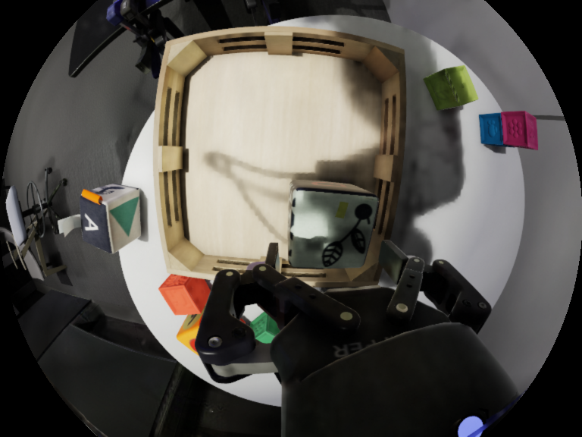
(1) what's the side-to-side gap from the fingers to the lime green block seen at <445, 84>
Options: left 17.5 cm | right 17.5 cm
Solution: right 17.5 cm
(2) How much left-right adjustment before the fingers are lined up with the patterned cube seen at <336, 220>?
Solution: Right 0.8 cm
(3) The pink block seen at <505, 140> is on the left or the right of the end effector?
Options: right | left
Solution: right
(4) Along the gripper's pointing direction, how far is the fingertip plane from the patterned cube seen at <336, 220>?
Solution: 1.2 cm
(5) Determine the axial distance between the fingertips and the blue block seen at <487, 130>.
Options: 3.1 cm | 5.0 cm | 12.8 cm | 8.0 cm
Solution: 8.0 cm
(6) To center the blue block seen at <487, 130> on the gripper's axis, what sideways and vertical motion is required?
Options: left 30.9 cm, up 15.8 cm | right 30.9 cm, down 15.8 cm | left 30.9 cm, down 15.8 cm | right 30.9 cm, up 15.8 cm
Solution: right 30.9 cm, up 15.8 cm
(7) How far ahead along the tool axis is the lime green block seen at <445, 84> from the TCP?
Options: 11.1 cm | 2.9 cm | 5.7 cm
Solution: 5.7 cm
(8) Along the approach axis only, how far from the fingertips to the surface at <477, 131>?
Options: 22.4 cm | 14.7 cm | 9.7 cm
Solution: 9.7 cm
